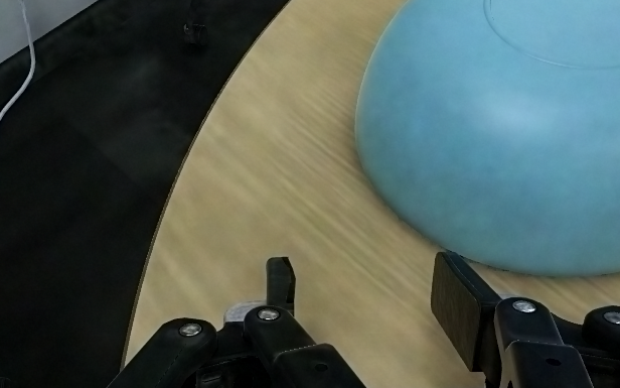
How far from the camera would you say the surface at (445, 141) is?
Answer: 0.204 m.
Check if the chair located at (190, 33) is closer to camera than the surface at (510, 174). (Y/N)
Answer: N.
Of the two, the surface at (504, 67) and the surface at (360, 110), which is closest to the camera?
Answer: The surface at (504, 67).
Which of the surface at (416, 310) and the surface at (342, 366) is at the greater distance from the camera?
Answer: The surface at (416, 310).
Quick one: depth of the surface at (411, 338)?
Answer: 0.208 m.
